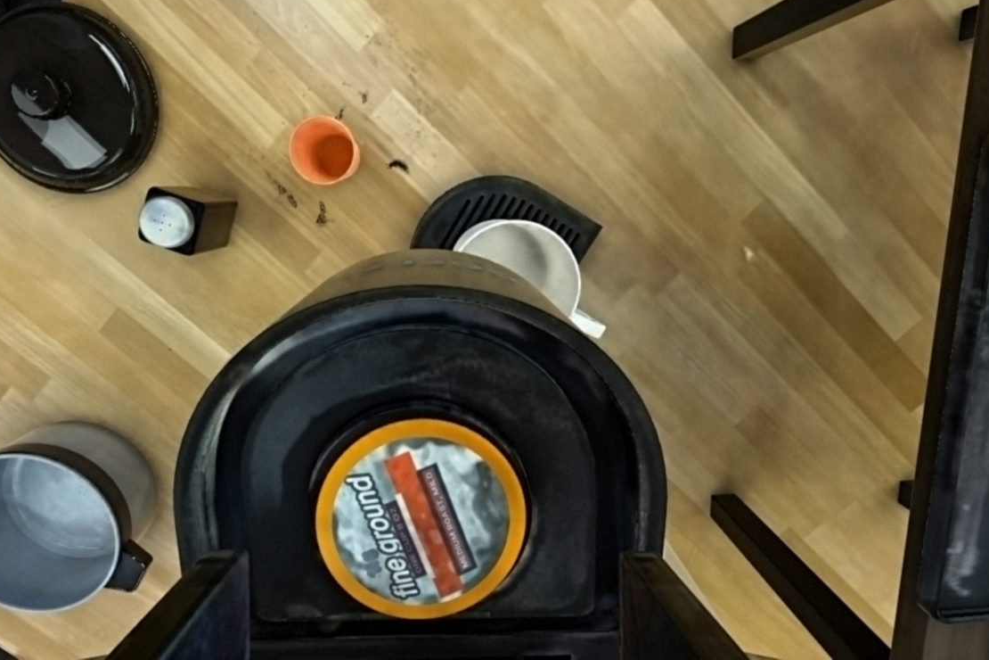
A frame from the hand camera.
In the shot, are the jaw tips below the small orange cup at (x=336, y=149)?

Yes.

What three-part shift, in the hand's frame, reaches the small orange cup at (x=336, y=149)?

75 millimetres to the left, 165 millimetres up and 264 millimetres forward from the fingertips.

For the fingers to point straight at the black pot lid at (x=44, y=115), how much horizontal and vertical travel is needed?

Just 252 millimetres to the left and 175 millimetres up.

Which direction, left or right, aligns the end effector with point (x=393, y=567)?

Going by the photo, left.

